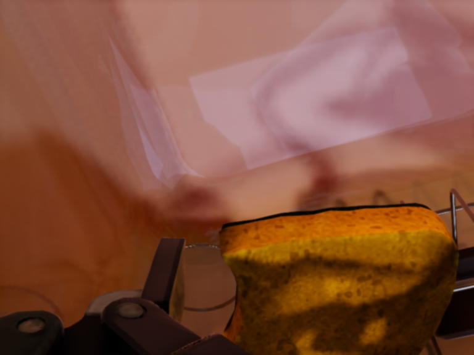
What is the remaining forward travel for the fingers to reach the wire sink caddy at (453, 193)? 2.7 inches.
What is the remaining forward travel for the fingers to reach the spot at (453, 195)? 2.7 inches.
What is the remaining forward travel for the fingers to reach the spot at (466, 269)? 1.1 inches.
What is the remaining forward travel for the fingers to reach the spot at (433, 344)? 2.3 inches.
Sideways adjustment for the wire sink caddy at (453, 193)? Right: 2.7 inches.
